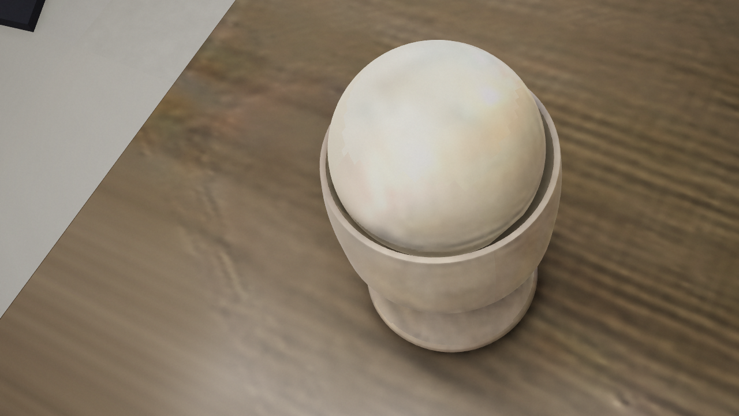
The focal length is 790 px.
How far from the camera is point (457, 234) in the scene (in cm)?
13.8

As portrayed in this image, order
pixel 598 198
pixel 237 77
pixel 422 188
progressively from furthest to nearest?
1. pixel 237 77
2. pixel 598 198
3. pixel 422 188

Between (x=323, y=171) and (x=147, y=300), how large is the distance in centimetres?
8.1

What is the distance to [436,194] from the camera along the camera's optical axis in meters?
0.132

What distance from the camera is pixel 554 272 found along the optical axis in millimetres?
196

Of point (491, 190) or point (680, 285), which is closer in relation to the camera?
point (491, 190)

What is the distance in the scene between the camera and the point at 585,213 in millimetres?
202

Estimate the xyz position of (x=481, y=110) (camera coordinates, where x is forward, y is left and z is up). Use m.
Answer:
(0.132, -0.019, 0.016)

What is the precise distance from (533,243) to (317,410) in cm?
7.2

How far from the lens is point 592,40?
228mm

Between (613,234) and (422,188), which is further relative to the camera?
(613,234)

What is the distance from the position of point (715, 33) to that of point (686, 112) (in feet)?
0.096

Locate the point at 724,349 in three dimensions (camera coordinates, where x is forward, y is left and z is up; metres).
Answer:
(0.181, -0.082, -0.033)

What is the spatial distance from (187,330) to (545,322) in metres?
0.090

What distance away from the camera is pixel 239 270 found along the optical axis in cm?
20.8

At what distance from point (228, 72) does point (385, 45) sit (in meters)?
0.049

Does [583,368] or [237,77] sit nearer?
[583,368]

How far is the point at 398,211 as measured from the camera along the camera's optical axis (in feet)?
0.445

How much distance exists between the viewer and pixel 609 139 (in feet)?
0.694

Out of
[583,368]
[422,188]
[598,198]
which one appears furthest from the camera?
[598,198]

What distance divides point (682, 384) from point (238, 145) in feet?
0.436

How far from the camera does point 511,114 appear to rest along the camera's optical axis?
0.135m

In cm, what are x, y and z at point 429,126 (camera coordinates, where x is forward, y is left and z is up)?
(13.0, -1.0, 1.3)
